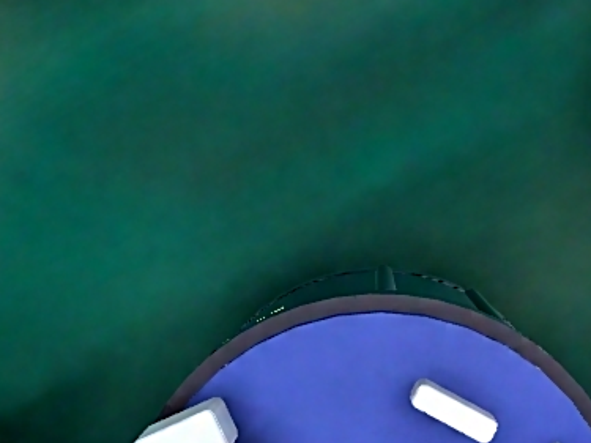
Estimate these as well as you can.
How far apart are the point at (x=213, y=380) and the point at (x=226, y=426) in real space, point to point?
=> Just about 0.006 meters.
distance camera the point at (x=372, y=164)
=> About 0.164 meters from the camera.
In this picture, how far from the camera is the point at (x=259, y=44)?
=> Its depth is about 0.165 meters.
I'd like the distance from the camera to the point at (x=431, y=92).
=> About 0.163 meters from the camera.
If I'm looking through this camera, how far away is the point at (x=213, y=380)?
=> The point at (x=213, y=380) sits about 0.115 meters away.
